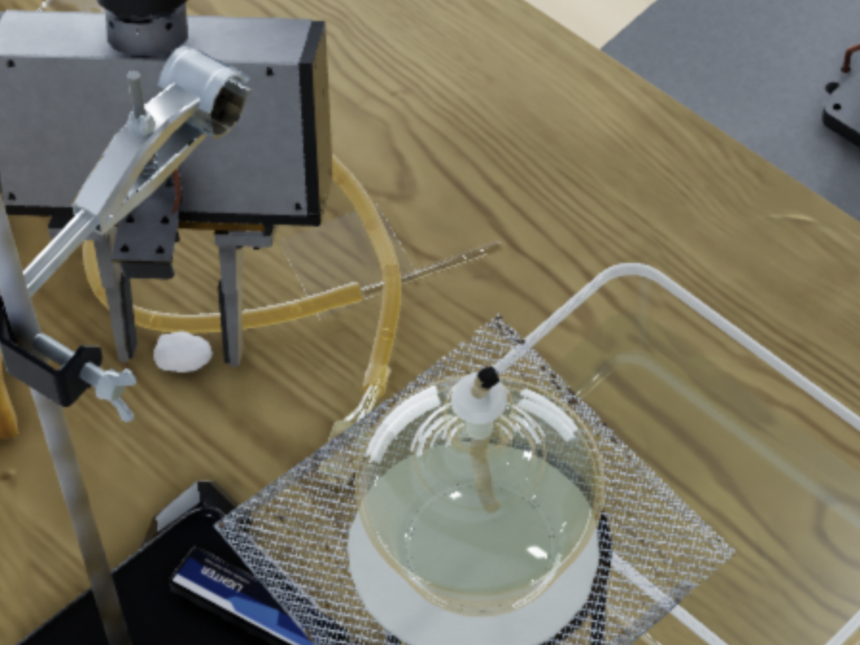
How much distance lies between the yellow rubber tube near (388, 275) and the round glass container near (459, 494), point to point? [centimetres] Answer: 31.4 cm
The round glass container — how wide is it in reality? [centimetres] Answer: 9.1 cm
